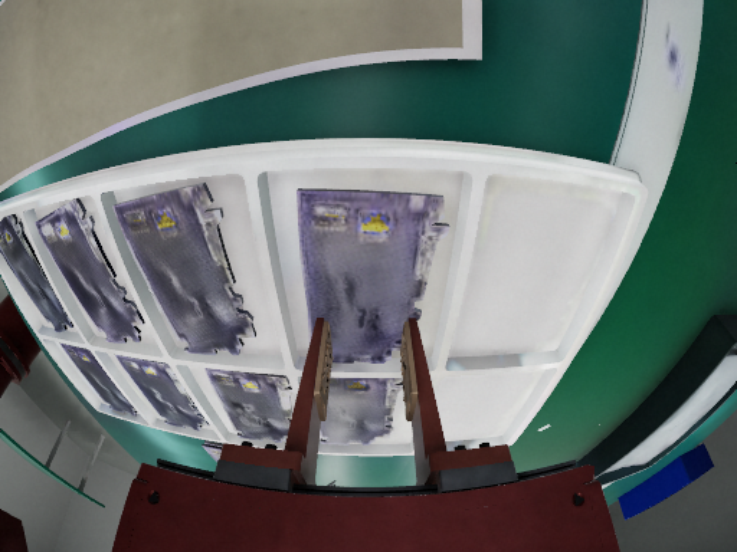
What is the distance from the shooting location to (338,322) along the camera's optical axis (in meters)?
0.147

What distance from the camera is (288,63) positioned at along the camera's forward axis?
0.086 meters

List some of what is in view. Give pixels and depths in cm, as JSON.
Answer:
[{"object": "white tray", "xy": [500, 355], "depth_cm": 16.5}, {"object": "blue bin", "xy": [659, 483], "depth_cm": 50.6}]

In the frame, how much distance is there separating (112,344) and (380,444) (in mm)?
210

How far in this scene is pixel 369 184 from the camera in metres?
0.112

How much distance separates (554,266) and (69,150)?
9.27 inches

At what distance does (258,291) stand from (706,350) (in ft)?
1.200

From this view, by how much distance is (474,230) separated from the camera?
11.2 cm

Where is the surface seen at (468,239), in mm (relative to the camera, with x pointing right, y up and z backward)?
(37, 14, -114)

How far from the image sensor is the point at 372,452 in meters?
0.223

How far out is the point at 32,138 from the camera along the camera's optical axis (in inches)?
3.48

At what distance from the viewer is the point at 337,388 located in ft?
0.583

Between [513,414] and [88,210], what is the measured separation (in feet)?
0.969

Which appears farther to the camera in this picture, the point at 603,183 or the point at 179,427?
the point at 179,427

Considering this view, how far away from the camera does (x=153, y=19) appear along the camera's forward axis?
7.2cm

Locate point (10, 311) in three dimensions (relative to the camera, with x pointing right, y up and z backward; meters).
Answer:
(-0.636, -0.063, -0.311)

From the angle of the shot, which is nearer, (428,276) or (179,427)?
(428,276)
